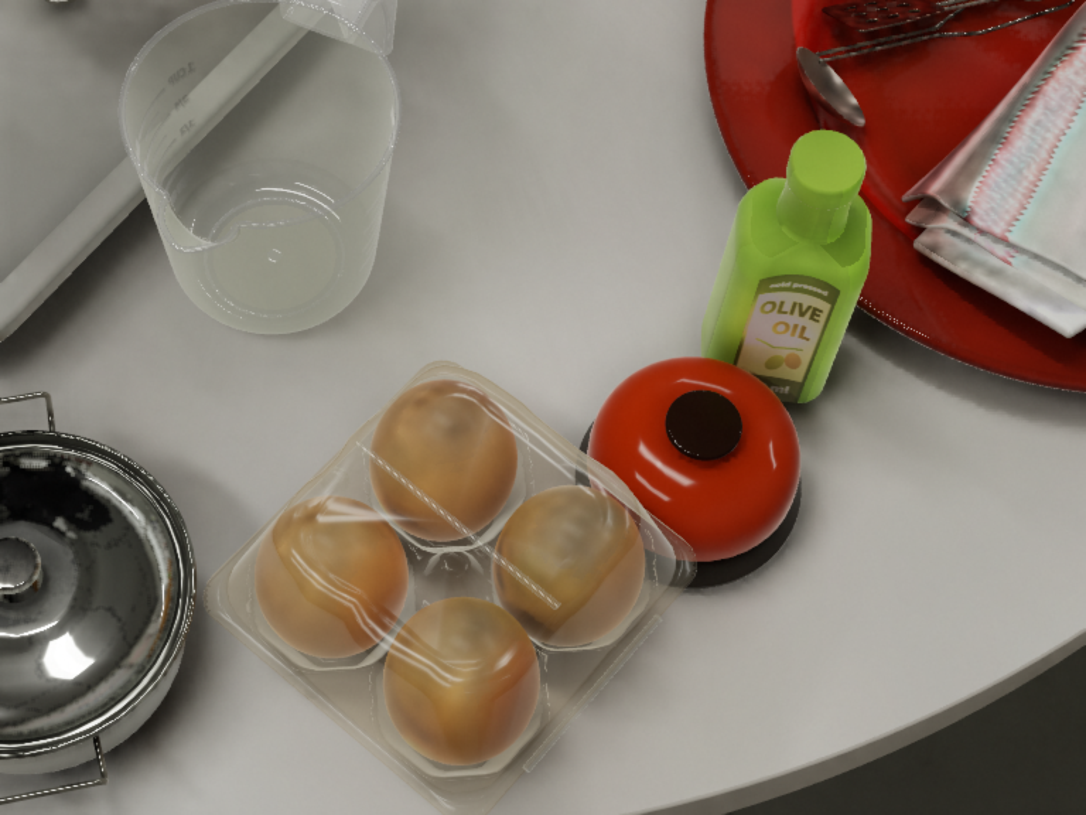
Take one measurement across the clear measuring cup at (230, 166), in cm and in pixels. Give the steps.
Real size ≈ 7.3 cm
Edge pixels: (134, 166), (389, 166)
Size in the image = 389 − 134 = 255 px
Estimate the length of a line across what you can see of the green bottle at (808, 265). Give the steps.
Real size ≈ 4.4 cm
Edge pixels: (726, 240), (863, 283)
Size in the image = √((863 − 726)² + (283 − 240)²) = 144 px
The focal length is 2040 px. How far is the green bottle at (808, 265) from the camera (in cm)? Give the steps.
Depth = focal length × real size ÷ size in the image = 2040 × 4.4 ÷ 144 = 62.3 cm
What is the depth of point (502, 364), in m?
0.66
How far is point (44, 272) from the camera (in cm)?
63.2
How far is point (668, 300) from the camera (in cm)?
67.8
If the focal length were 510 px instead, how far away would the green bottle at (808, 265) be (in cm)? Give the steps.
Depth = focal length × real size ÷ size in the image = 510 × 4.4 ÷ 144 = 15.6 cm
